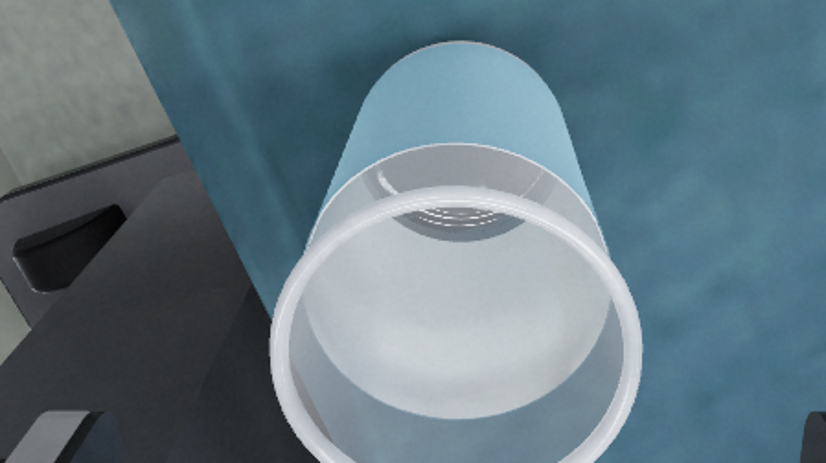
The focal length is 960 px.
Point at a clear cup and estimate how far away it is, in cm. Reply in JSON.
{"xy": [451, 395], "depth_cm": 17.3}
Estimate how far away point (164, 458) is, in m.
0.38
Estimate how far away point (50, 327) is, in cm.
54.2
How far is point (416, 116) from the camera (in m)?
0.17
